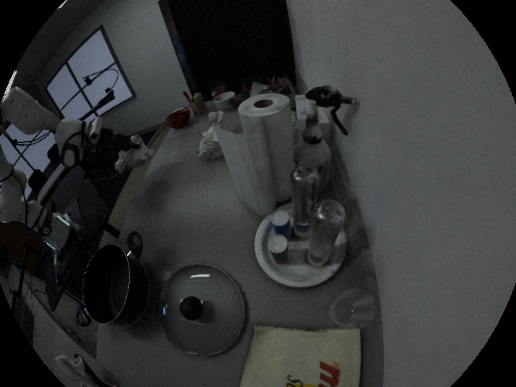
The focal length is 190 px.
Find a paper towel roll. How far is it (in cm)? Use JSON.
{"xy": [265, 150], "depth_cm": 37.5}
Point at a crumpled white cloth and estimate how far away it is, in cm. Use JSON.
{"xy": [135, 159], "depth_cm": 59.8}
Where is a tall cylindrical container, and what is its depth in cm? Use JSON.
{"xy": [329, 232], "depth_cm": 25.8}
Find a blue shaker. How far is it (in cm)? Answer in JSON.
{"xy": [282, 218], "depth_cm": 40.9}
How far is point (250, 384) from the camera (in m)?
0.256
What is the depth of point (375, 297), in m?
0.256
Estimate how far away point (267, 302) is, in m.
0.381
